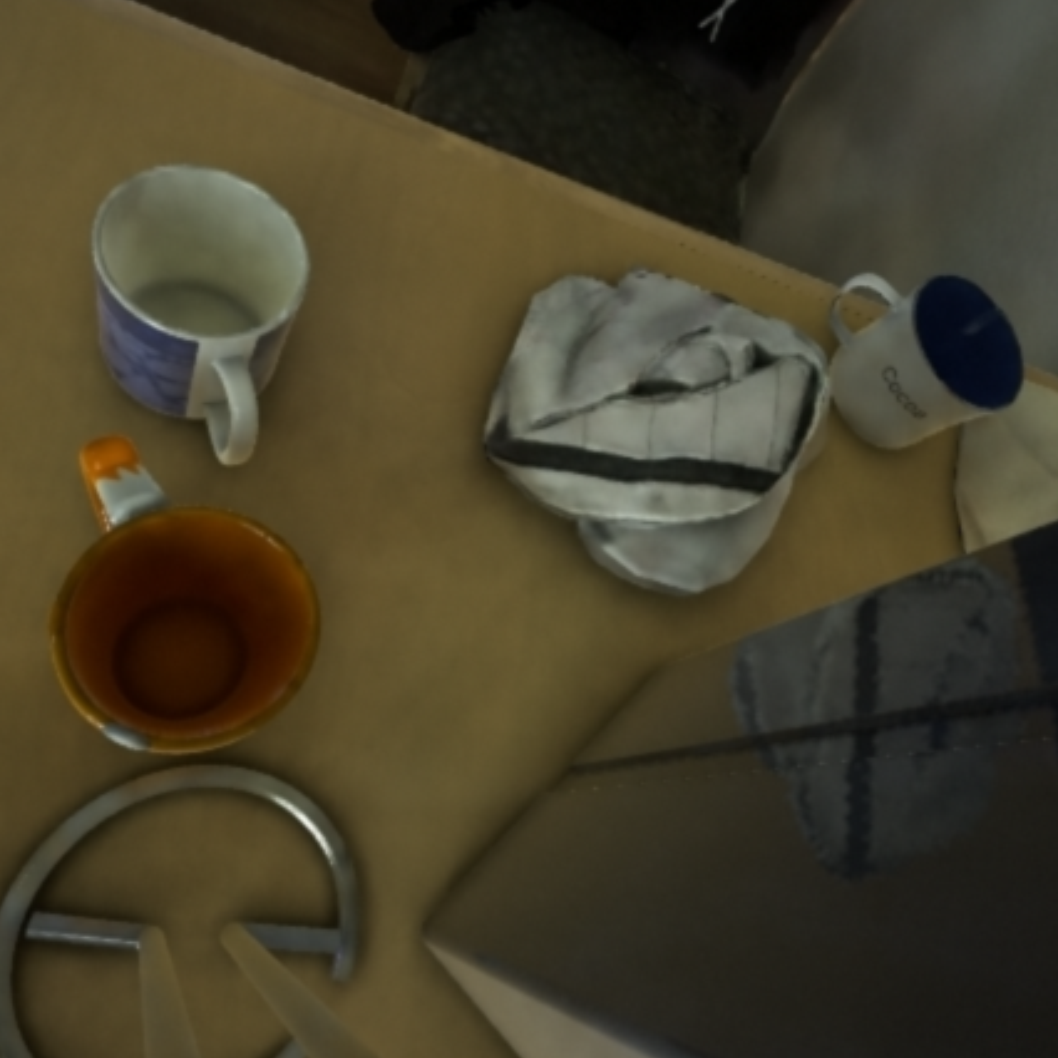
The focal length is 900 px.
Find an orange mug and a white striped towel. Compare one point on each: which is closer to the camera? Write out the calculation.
Orange mug: pixel (127, 629), depth ≈ 37.6 cm
White striped towel: pixel (661, 408), depth ≈ 47.7 cm
Comparison: 37.6 < 47.7
Closer: orange mug
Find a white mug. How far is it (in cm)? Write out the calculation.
Position in the image: (912, 353)
Opposite edges: (831, 360), (1023, 360)
Apparent size = 1023 − 831 = 192 px
True size ≈ 12.3 cm
Distance = focal length × true size / apparent size = 900 × 12.3 / 192 = 57.7 cm
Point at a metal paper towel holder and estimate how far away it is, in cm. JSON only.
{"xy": [306, 1012], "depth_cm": 20.1}
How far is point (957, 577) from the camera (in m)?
0.308
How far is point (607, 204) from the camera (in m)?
0.579
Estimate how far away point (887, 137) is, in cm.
122.0
